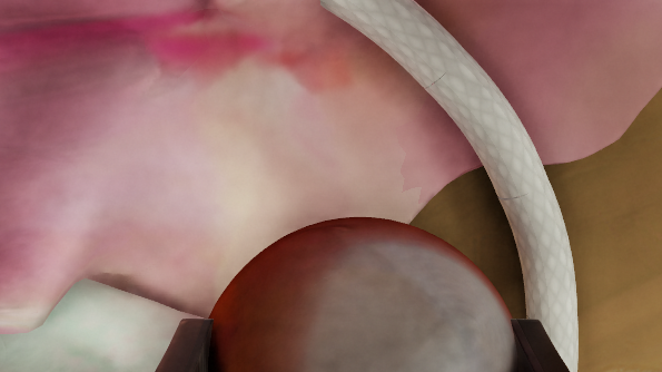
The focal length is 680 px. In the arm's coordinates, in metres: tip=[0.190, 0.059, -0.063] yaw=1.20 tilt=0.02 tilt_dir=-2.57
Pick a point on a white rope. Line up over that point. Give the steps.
White rope: pixel (512, 157)
Spot straight below the gripper: (359, 285)
Offset right in the picture ≈ 0.037 m
Offset up in the picture ≈ 0.040 m
Picture right, in the arm's axes = (cos(yaw), sin(yaw)) = (cos(1.20), sin(1.20)) = (0.362, 0.932)
Picture up, in the arm's axes = (-sin(yaw), cos(yaw)) = (-0.932, 0.362)
Move = offset right × picture right + offset up × picture up = 0.037 × (0.362, 0.932) + 0.040 × (-0.932, 0.362) = (-0.024, 0.049) m
Target = tip + move = (0.190, 0.059) + (-0.024, 0.049) = (0.166, 0.108) m
Length of the move = √((-0.024)² + 0.049²) = 0.055 m
Already lined up (within 0.02 m)? 0.055 ≥ 0.02, so no
